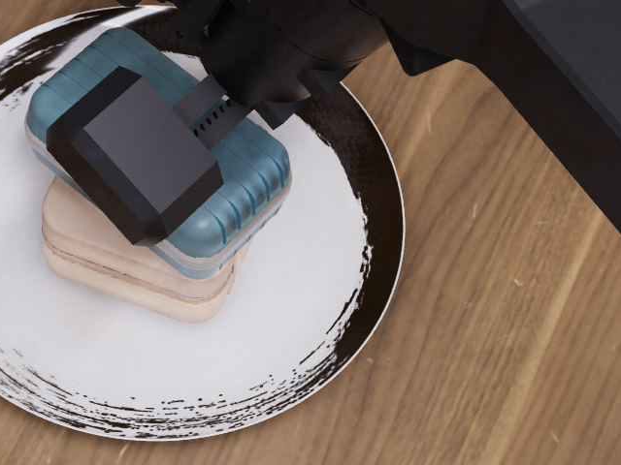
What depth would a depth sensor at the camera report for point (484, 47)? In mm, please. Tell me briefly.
Estimated at 498 millimeters.
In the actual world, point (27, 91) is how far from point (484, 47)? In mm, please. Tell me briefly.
Straight line: 439 millimeters.
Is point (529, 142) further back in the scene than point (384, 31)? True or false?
True
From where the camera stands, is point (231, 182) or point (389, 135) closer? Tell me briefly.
Point (231, 182) sits closer.
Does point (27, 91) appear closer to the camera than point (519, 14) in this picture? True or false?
False
